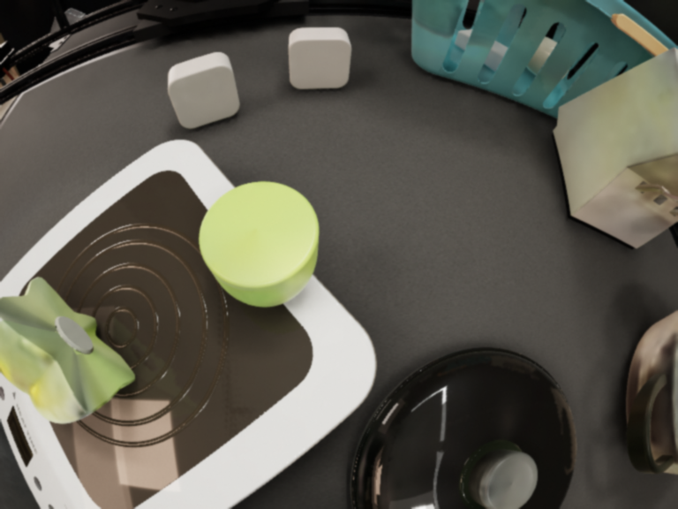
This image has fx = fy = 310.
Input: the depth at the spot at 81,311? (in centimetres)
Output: The depth is 9.6 centimetres.
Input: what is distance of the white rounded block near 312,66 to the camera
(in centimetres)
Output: Its depth is about 18.8 centimetres.
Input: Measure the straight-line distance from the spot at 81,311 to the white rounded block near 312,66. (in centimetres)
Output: Roughly 19.7 centimetres in a straight line.
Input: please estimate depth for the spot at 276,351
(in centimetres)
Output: It's roughly 9.8 centimetres from the lens.
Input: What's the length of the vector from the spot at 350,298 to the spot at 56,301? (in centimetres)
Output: Approximately 12.2 centimetres.
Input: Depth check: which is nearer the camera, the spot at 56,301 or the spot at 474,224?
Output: The spot at 56,301 is closer to the camera.
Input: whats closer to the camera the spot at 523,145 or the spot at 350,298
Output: The spot at 350,298 is closer to the camera.
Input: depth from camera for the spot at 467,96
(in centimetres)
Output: Around 22.3 centimetres.
